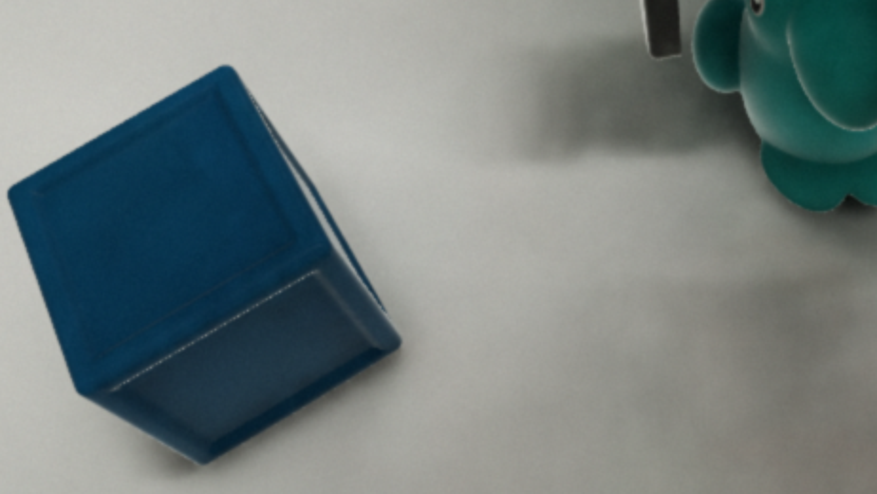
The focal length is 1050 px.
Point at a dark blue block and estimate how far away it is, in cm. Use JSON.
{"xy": [190, 221], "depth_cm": 21.0}
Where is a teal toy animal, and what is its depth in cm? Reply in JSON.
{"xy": [828, 44], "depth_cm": 18.7}
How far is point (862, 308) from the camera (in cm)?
22.8
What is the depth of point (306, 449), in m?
0.237
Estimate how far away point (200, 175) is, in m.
0.214
